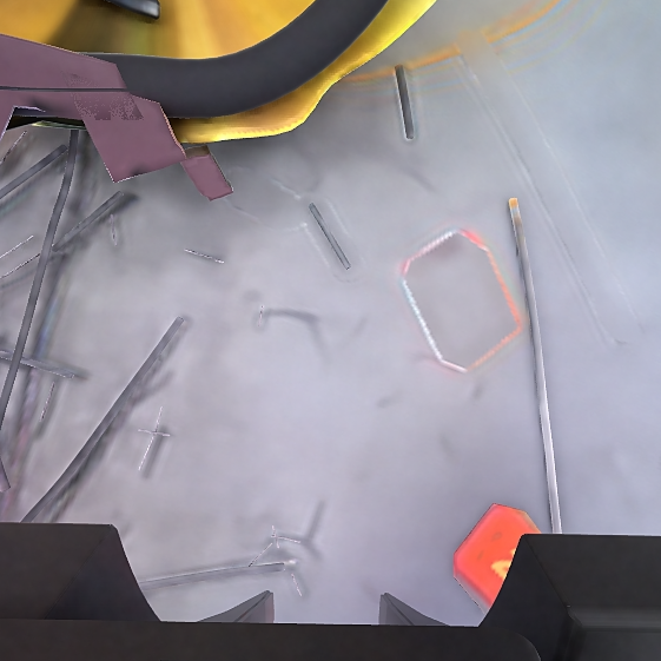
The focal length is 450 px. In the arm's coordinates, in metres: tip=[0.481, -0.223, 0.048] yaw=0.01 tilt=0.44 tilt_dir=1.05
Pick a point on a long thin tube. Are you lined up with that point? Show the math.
Long thin tube: at (536, 351)
Going straight down, the gripper lands at: (289, 505)
Error right in the picture ≈ 0.145 m
Error up in the picture ≈ 0.084 m
Picture right, in the arm's axes = (cos(yaw), sin(yaw)) = (cos(0.01), sin(0.01)) = (1.000, 0.010)
Picture up, in the arm's axes = (-sin(yaw), cos(yaw)) = (-0.010, 1.000)
Move = error right × picture right + error up × picture up = 0.145 × (1.000, 0.010) + 0.084 × (-0.010, 1.000) = (0.144, 0.085) m
Goal = tip + move = (0.481, -0.223) + (0.144, 0.085) = (0.625, -0.138) m
Distance to move = √(0.144² + 0.085²) = 0.167 m
Lined up (within 0.02 m)? 0.167 ≥ 0.02, so no
